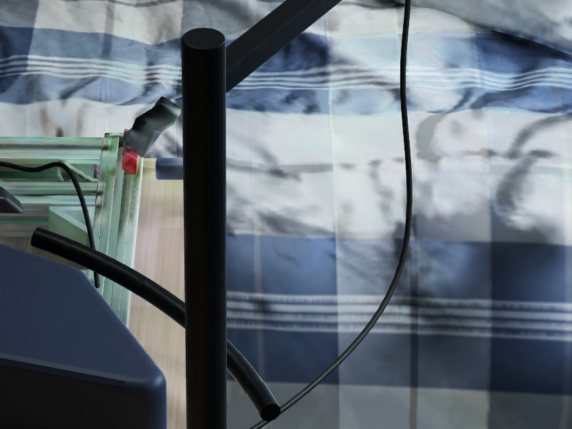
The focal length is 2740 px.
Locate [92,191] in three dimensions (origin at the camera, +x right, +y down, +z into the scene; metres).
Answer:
(-0.179, -0.021, 2.536)

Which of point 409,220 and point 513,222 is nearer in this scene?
point 409,220

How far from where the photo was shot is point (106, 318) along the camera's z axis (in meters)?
2.28

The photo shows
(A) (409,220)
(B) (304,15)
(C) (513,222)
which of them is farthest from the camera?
(C) (513,222)

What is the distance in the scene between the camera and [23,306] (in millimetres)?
2294

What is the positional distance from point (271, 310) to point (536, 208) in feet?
0.92

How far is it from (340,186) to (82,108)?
0.891ft

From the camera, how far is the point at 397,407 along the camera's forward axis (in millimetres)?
2747

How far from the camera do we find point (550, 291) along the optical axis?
268.6 cm

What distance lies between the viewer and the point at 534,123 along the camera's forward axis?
2.73 metres

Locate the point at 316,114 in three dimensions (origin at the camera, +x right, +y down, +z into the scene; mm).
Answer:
(30, -101, 2755)

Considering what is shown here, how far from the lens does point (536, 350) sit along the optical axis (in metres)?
2.71

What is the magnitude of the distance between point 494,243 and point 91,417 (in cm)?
58.3

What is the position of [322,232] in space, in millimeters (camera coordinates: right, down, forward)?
(36, 18, 2690)

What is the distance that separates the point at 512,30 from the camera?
9.388 ft

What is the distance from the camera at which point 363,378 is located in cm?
273.1

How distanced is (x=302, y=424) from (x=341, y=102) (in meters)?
0.33

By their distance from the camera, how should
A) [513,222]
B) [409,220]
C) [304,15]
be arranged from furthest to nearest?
[513,222] > [409,220] > [304,15]

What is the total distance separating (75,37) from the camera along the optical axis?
2872 millimetres

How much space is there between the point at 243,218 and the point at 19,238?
25.7 centimetres

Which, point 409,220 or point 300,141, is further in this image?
point 300,141

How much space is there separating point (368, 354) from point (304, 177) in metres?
0.19

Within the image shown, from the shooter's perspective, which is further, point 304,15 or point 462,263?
point 462,263
